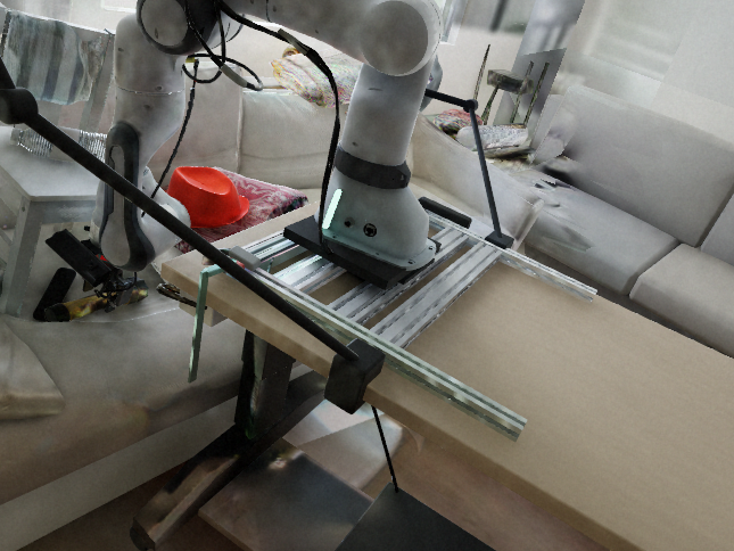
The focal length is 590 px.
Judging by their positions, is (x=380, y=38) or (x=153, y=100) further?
(x=153, y=100)

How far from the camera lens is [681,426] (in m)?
0.84

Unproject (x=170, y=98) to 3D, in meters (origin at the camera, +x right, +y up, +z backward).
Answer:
(-0.321, 0.290, -0.977)

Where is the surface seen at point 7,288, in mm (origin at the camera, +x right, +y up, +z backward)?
(-697, -25, -1168)

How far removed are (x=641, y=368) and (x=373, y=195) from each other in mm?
528

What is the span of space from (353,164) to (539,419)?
47.6cm

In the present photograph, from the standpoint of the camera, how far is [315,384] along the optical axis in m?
1.57

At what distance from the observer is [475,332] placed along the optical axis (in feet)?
3.05

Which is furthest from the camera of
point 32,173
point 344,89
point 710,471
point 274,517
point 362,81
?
point 344,89

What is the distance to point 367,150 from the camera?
0.92 meters

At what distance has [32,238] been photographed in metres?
1.13

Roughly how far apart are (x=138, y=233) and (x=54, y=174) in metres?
0.30

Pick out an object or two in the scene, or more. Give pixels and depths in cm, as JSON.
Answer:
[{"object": "red hat", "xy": [209, 199], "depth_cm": 146.7}]

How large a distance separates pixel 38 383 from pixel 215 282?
400mm

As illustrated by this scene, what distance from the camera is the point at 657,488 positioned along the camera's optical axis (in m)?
0.72

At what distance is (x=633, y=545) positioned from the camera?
63.8cm

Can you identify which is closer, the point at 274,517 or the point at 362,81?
the point at 362,81

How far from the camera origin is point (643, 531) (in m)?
0.66
